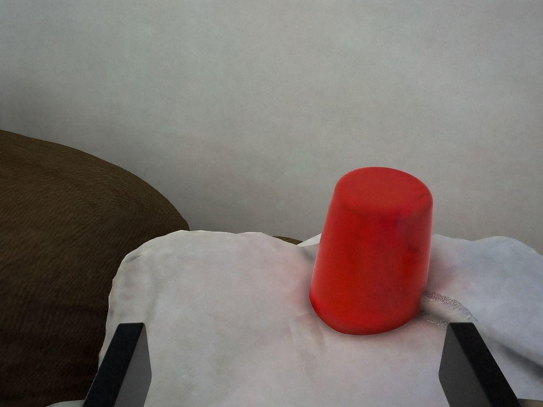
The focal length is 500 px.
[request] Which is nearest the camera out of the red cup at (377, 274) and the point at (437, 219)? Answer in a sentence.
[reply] The red cup at (377, 274) is closer to the camera.
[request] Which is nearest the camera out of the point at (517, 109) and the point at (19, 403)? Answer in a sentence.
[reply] The point at (19, 403) is closer to the camera.
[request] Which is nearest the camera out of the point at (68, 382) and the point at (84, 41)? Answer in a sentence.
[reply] The point at (68, 382) is closer to the camera.
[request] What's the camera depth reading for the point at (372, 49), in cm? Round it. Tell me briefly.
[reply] Looks like 50 cm.
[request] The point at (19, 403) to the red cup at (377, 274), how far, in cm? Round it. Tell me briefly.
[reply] ~27 cm
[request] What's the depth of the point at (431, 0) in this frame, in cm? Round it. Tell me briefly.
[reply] Approximately 47 cm.
